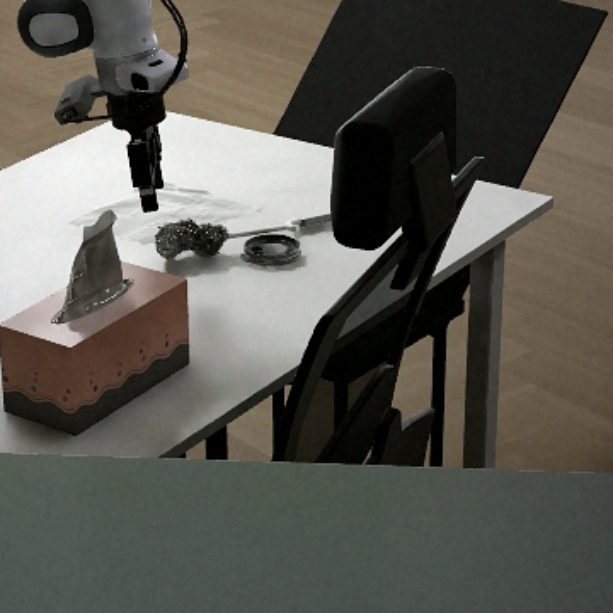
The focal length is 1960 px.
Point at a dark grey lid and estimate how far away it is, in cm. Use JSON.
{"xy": [273, 254], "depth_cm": 282.6}
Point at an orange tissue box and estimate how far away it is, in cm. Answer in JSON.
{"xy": [118, 358], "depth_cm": 240.6}
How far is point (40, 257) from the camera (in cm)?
287.6
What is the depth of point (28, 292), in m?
2.768
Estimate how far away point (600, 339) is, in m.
4.135
